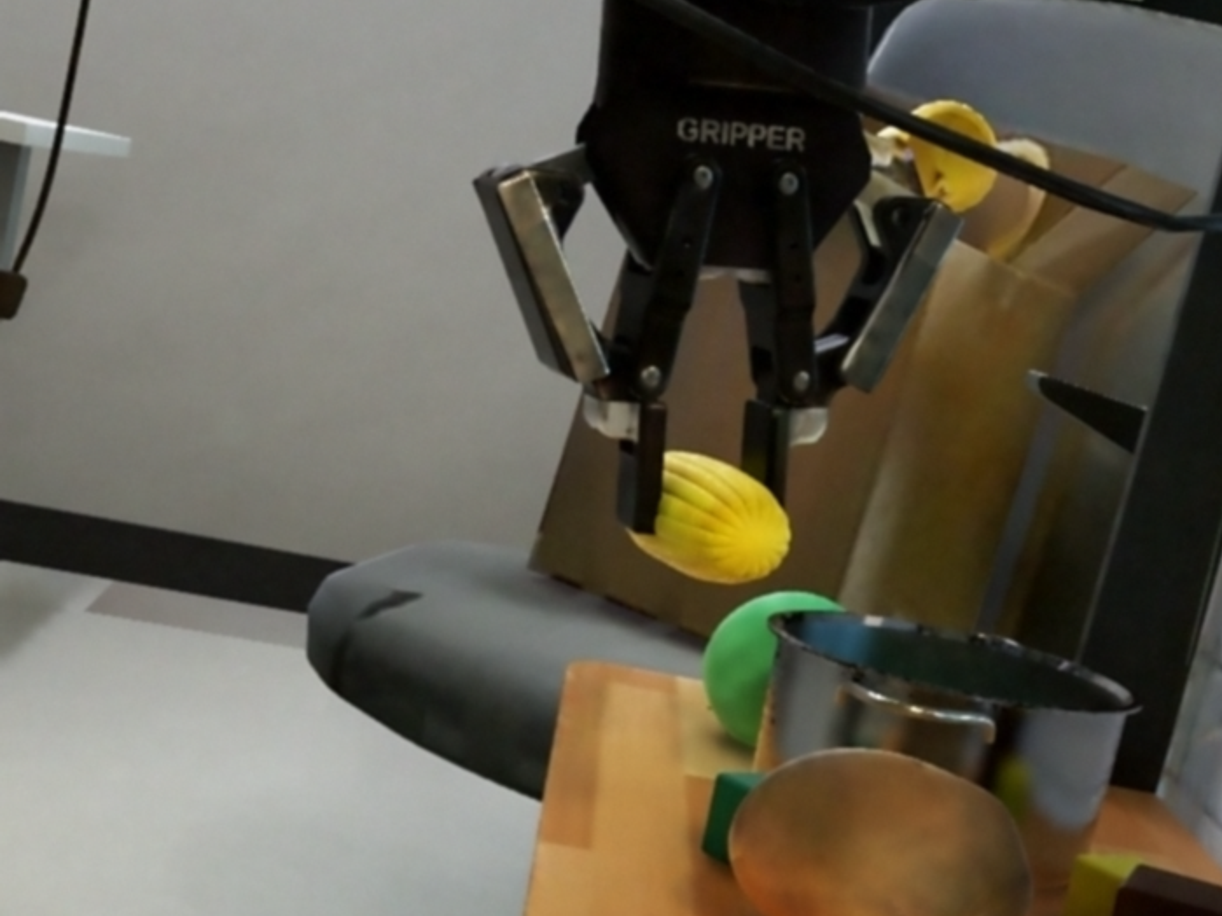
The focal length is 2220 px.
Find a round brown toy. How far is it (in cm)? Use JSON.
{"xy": [906, 860], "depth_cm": 56.8}
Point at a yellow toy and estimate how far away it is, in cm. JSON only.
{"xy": [736, 511], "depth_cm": 59.6}
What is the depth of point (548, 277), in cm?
59.1
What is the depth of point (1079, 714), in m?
0.699
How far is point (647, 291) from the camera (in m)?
0.608
